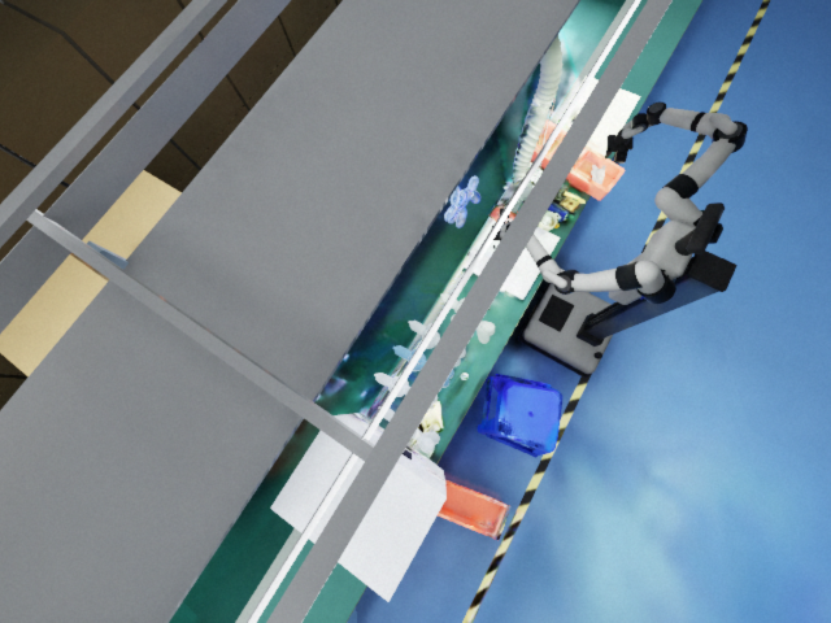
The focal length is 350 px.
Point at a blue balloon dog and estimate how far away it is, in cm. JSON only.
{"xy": [460, 195], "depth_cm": 158.0}
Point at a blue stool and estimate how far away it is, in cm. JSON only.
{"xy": [523, 423], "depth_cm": 184.9}
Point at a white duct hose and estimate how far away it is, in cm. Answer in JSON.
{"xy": [538, 121], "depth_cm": 162.9}
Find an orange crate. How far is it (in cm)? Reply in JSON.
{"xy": [581, 177], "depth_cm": 173.4}
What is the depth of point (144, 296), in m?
0.81
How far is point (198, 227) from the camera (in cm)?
97.0
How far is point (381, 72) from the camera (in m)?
1.06
